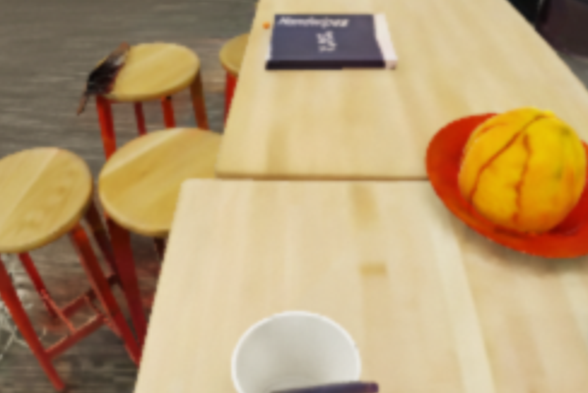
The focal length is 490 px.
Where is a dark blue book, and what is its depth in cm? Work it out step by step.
Pixel: (369, 49)
Opposite edges: (270, 42), (390, 42)
Size in the image = 390 − 270 = 120 px
Real size ≈ 20.7 cm
Distance from the camera = focal length × real size ÷ size in the image = 490 × 20.7 ÷ 120 = 84.5 cm
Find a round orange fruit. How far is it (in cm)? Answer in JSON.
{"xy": [541, 172], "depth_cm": 41.3}
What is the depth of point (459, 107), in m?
0.674
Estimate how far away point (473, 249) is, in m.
0.458
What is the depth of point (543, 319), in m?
0.382
